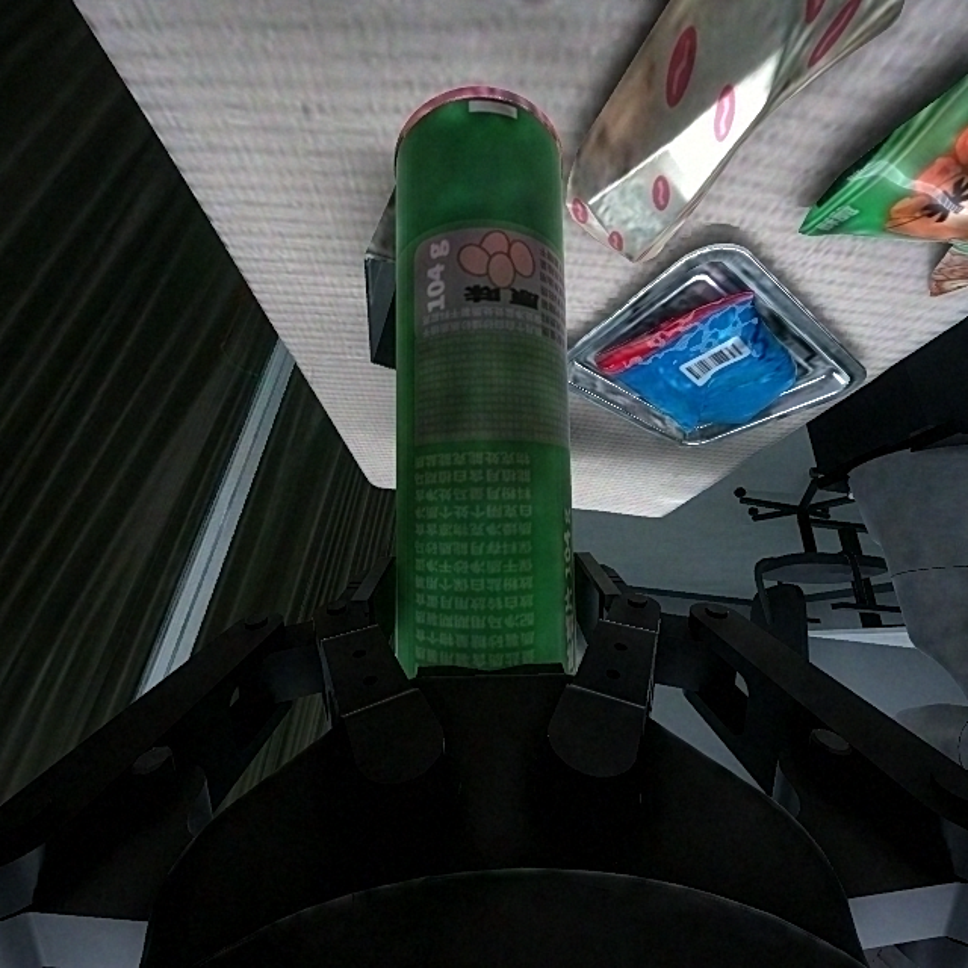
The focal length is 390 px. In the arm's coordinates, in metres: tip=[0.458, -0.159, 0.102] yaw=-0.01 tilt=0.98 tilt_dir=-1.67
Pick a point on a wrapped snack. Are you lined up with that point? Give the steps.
Wrapped snack: pixel (728, 82)
Where the gripper would land if lowered straight down: (499, 431)
Error right in the picture ≈ 0.089 m
Error up in the picture ≈ 0.060 m
Picture right, in the arm's axes = (cos(yaw), sin(yaw)) = (cos(-0.01), sin(-0.01)) = (1.000, -0.010)
Picture up, in the arm's axes = (-sin(yaw), cos(yaw)) = (0.010, 1.000)
Move = error right × picture right + error up × picture up = 0.089 × (1.000, -0.010) + 0.060 × (0.010, 1.000) = (0.090, 0.059) m
New position = tip + move = (0.458, -0.159) + (0.090, 0.059) = (0.548, -0.100) m
Distance to move = √(0.090² + 0.059²) = 0.108 m
Lined up (within 0.02 m)? 0.108 ≥ 0.02, so no
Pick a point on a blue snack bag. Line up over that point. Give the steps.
Blue snack bag: pixel (741, 368)
Where the gripper would land if lowered straight down: (499, 431)
Error right in the picture ≈ 0.208 m
Error up in the picture ≈ -0.126 m (as if seen from straight overhead; perspective puts the point's pixel above the landing spot)
Picture right, in the arm's axes = (cos(yaw), sin(yaw)) = (cos(-0.01), sin(-0.01)) = (1.000, -0.010)
Picture up, in the arm's axes = (-sin(yaw), cos(yaw)) = (0.010, 1.000)
Move = error right × picture right + error up × picture up = 0.208 × (1.000, -0.010) + (-0.126) × (0.010, 1.000) = (0.207, -0.128) m
New position = tip + move = (0.458, -0.159) + (0.207, -0.128) = (0.665, -0.287) m
Distance to move = √(0.207² + (-0.128)²) = 0.243 m
Already lined up (within 0.02 m)? 0.243 ≥ 0.02, so no
